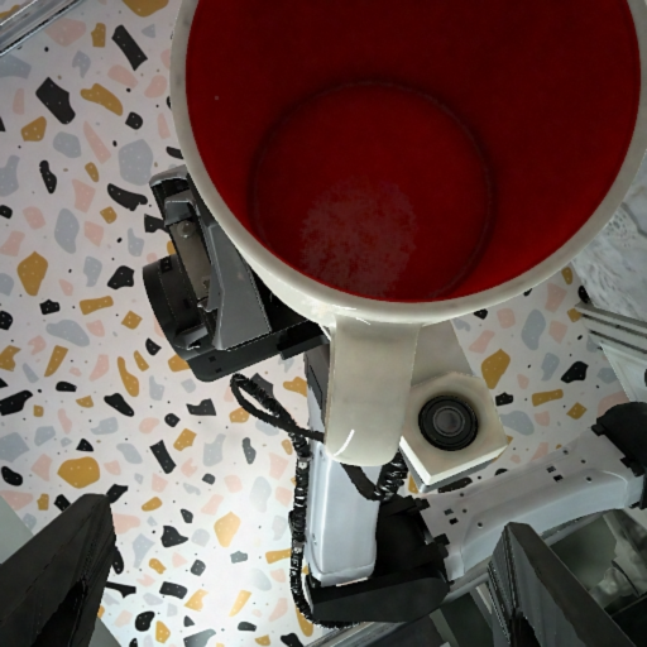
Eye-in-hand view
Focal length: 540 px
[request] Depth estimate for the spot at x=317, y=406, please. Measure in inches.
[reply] 14.2 inches
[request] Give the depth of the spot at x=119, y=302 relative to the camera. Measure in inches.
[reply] 32.0 inches
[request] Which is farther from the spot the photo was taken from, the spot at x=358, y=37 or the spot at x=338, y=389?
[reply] the spot at x=358, y=37
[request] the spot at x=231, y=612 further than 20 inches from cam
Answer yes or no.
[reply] yes
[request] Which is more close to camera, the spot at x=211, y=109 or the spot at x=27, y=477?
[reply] the spot at x=211, y=109
